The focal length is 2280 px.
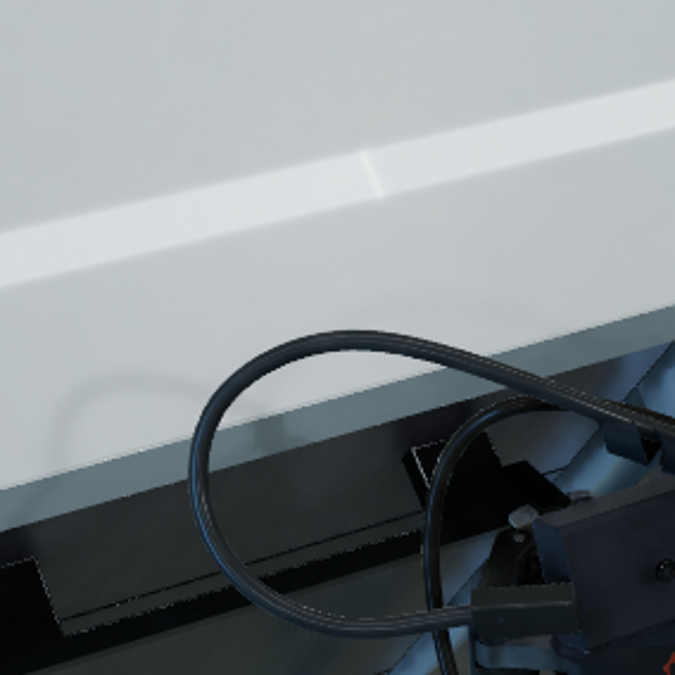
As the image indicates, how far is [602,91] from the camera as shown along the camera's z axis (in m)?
0.829

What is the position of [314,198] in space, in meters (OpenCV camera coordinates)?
(-0.008, -0.047, 0.780)

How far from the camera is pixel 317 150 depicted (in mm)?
789

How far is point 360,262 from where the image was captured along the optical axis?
774 millimetres

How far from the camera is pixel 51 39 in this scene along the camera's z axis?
0.782 metres

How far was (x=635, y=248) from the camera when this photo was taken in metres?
0.803

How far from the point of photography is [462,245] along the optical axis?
2.580 ft

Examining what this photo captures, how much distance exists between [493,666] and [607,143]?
0.195 metres

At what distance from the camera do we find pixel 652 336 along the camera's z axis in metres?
0.820

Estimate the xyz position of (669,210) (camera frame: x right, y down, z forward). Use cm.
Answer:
(11.9, -4.6, 81.4)

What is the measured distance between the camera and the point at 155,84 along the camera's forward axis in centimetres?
78.5

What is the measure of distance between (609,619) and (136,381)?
0.181 meters

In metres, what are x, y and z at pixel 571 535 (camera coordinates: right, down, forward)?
(0.066, 0.056, 0.639)

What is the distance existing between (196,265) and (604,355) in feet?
0.521

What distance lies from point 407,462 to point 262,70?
17.3 centimetres

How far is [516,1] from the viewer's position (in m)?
0.837
